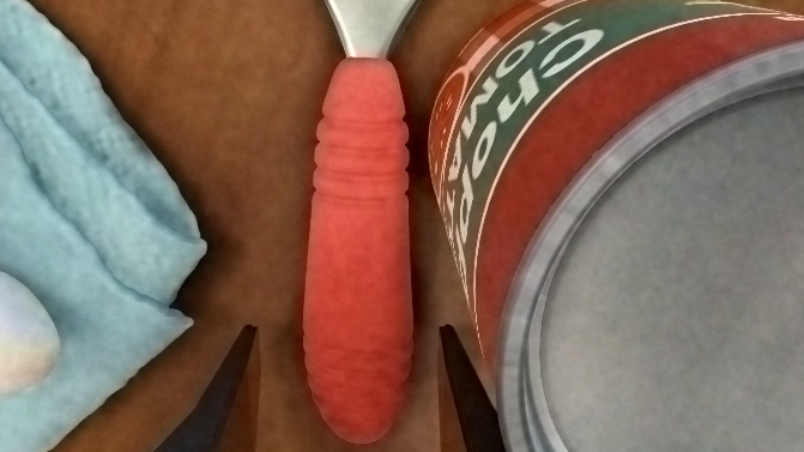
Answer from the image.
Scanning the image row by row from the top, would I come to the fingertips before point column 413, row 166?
No.
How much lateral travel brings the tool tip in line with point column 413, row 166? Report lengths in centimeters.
Approximately 1.4cm right.
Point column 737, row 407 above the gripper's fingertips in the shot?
No.
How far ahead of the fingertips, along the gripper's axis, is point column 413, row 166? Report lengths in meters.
That'd be 0.011m.
